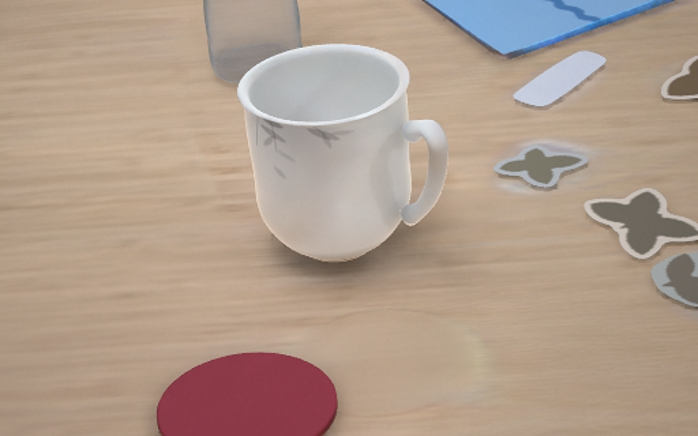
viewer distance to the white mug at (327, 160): 1.3 m
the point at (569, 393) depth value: 1.2 m
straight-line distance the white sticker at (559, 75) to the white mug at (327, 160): 0.3 m
